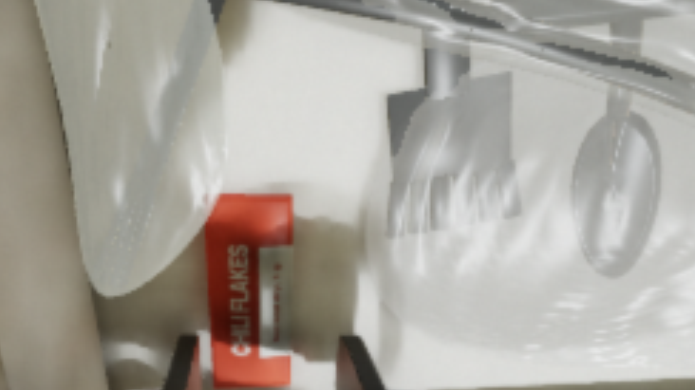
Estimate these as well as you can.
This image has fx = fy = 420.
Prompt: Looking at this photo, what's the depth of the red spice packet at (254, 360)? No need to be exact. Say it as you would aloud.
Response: thirteen centimetres

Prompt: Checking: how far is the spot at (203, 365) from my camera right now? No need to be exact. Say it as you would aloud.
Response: thirteen centimetres

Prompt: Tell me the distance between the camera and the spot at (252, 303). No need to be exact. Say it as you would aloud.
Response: thirteen centimetres

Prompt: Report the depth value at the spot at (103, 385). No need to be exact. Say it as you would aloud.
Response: twelve centimetres

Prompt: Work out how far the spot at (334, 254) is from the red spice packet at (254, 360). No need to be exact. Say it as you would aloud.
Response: five centimetres

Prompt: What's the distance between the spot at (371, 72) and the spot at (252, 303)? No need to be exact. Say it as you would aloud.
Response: eight centimetres

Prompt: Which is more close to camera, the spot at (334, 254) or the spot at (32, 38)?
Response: the spot at (32, 38)

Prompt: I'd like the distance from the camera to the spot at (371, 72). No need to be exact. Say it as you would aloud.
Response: thirteen centimetres

